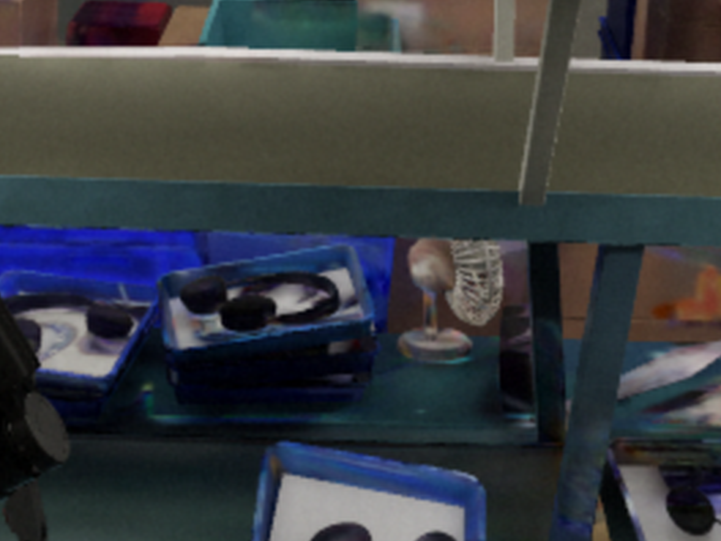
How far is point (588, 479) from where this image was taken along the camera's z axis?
1.659 metres

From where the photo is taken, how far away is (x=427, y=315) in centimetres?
240.7

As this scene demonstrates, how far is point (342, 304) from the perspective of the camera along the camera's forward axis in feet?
7.626

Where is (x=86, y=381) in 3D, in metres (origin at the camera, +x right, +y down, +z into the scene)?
(-0.374, 0.151, 2.175)

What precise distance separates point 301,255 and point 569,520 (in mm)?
849

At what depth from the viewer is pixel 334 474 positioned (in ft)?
5.508

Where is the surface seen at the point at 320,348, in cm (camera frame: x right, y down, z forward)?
(-5.6, 11.1, 226.0)

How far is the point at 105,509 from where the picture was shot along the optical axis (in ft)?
6.560

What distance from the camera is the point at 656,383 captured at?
2.326 m

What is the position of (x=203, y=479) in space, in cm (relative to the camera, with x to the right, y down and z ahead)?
(-20.4, 27.2, 206.9)

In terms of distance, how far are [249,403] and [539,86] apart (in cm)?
98.9

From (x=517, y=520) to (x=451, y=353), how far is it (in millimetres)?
442

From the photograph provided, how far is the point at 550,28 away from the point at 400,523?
23.17 inches

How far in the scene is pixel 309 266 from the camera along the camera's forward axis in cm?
241.9

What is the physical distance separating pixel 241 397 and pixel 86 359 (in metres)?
0.232

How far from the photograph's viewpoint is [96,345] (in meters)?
2.315

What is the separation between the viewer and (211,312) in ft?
7.584
